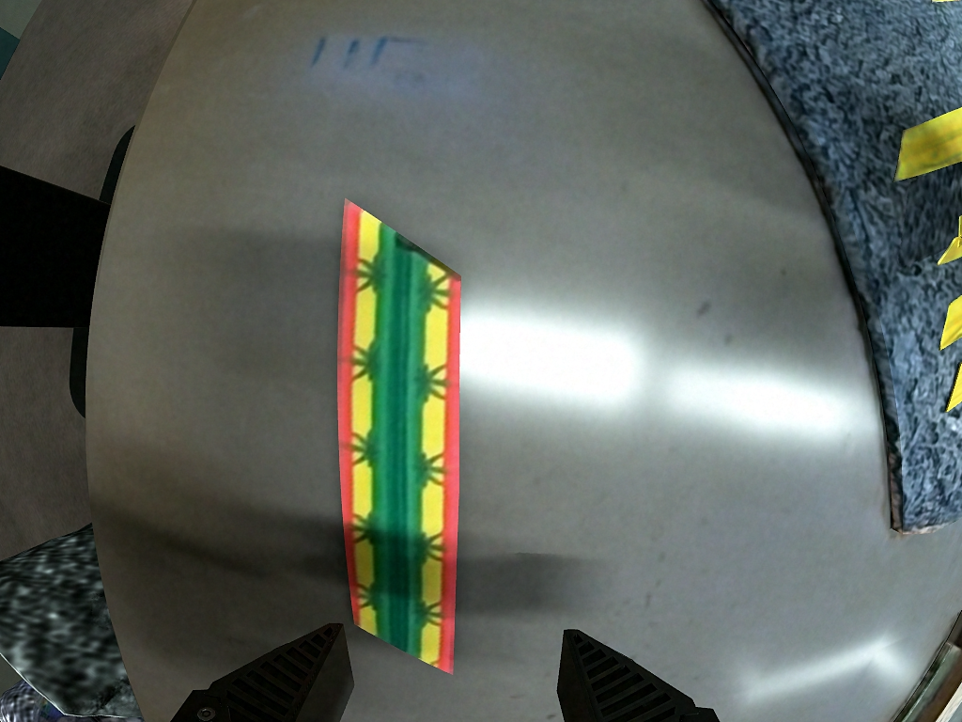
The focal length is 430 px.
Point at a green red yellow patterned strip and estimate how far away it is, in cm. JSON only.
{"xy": [394, 294], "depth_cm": 15.7}
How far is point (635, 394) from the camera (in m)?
0.16
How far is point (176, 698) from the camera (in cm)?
16.9
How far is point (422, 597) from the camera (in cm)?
16.2
